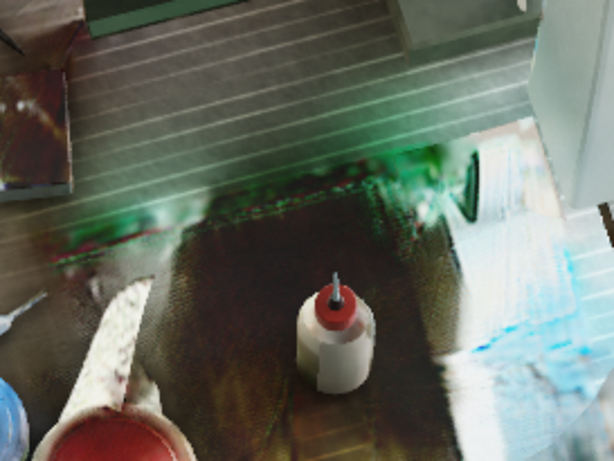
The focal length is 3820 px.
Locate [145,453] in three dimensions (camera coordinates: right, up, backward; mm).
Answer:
(-90, -123, -2118)

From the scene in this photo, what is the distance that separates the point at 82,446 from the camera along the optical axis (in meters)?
2.120

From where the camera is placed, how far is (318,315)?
6.817 feet

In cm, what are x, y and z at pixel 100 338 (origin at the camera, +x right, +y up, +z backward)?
(-11.6, -6.1, -214.2)

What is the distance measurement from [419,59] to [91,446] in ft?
0.999

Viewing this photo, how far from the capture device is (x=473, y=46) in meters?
2.227

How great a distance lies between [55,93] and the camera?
7.244 ft

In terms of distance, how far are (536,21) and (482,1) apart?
3.4 centimetres

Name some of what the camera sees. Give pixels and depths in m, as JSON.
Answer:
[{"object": "white bottle", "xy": [354, 349], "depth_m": 2.093}]

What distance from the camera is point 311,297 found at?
2.099 metres

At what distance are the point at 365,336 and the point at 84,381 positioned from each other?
6.53 inches

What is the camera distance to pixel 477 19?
2.213m

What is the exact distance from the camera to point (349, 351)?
6.868 ft

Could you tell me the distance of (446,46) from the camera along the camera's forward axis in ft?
7.271

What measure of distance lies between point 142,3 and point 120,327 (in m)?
0.210
